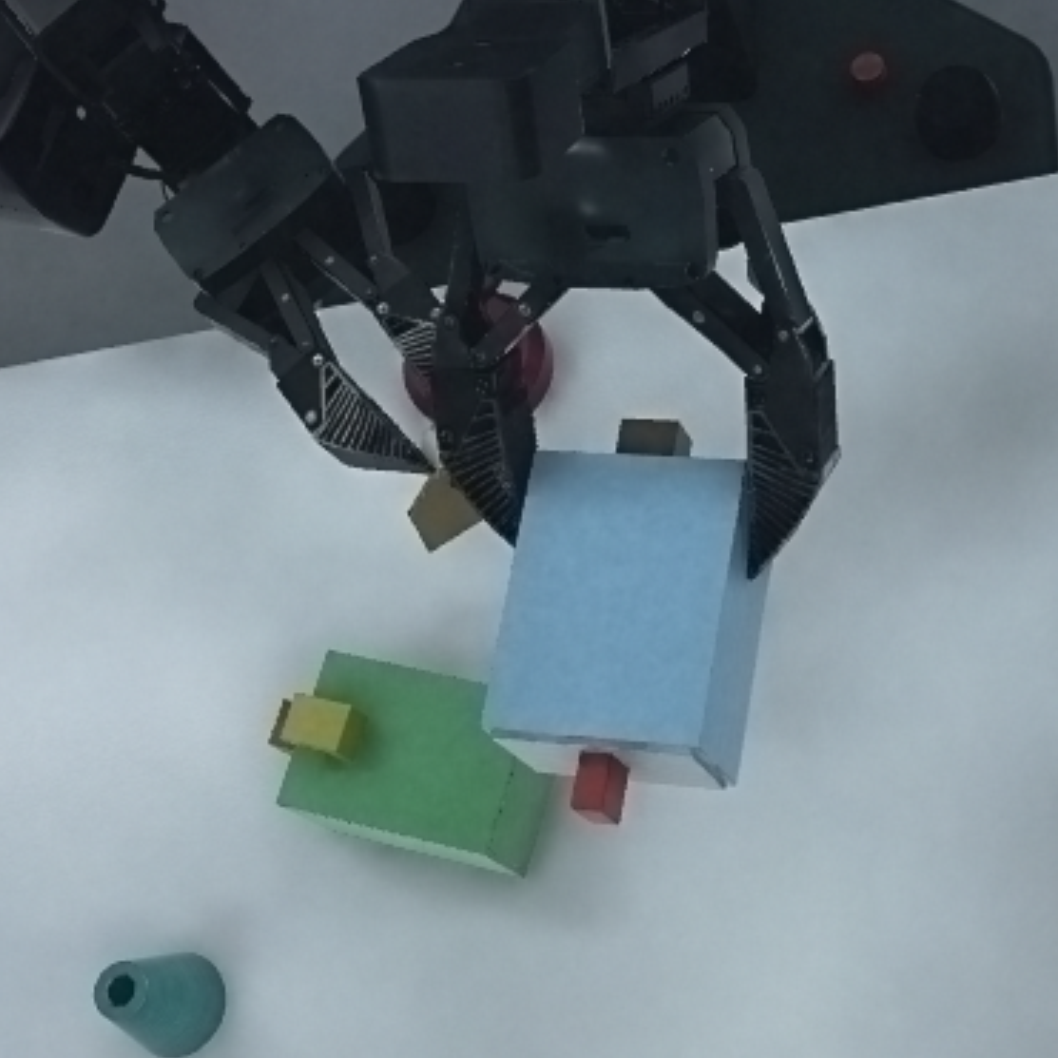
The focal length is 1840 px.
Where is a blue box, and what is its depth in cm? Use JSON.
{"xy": [671, 611], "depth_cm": 62.7}
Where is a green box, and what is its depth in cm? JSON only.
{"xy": [403, 759], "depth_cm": 81.3}
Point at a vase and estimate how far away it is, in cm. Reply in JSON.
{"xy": [175, 988], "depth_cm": 82.8}
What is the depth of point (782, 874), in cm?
81.6
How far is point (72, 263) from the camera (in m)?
1.999
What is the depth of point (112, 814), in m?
0.899
